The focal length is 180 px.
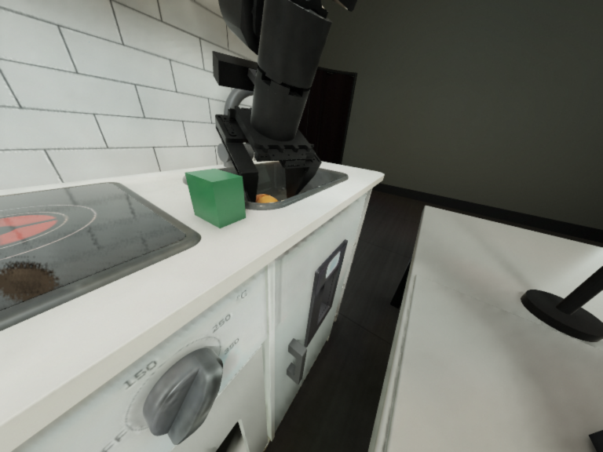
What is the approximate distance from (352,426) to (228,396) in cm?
47.0

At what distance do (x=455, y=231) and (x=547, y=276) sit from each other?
0.16 metres

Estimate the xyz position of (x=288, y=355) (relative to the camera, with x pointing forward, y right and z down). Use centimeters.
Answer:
(27.7, -2.0, 20.1)

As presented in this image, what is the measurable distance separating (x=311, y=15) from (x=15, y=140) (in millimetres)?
304

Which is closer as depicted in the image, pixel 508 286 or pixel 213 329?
pixel 213 329

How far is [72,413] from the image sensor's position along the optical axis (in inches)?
2.75

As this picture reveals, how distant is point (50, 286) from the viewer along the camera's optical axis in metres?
0.08

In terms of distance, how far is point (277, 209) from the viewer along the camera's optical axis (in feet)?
0.62

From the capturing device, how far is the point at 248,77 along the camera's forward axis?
0.23 metres

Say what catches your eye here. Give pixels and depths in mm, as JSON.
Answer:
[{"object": "oven knob", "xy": [179, 385], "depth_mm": 94}, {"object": "green block", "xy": [210, 199], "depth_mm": 136}]

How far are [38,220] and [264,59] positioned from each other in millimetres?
216

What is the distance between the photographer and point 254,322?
6.36 inches

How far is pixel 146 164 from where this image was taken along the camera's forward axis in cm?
26.5

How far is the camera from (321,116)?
59.37 inches

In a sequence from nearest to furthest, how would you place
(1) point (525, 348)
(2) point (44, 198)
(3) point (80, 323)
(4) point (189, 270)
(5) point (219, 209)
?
1. (3) point (80, 323)
2. (4) point (189, 270)
3. (5) point (219, 209)
4. (2) point (44, 198)
5. (1) point (525, 348)

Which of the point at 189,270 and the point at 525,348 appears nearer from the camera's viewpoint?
the point at 189,270

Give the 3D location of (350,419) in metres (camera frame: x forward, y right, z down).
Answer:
(0.447, 0.124, 0.488)

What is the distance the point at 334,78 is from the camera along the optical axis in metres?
1.39
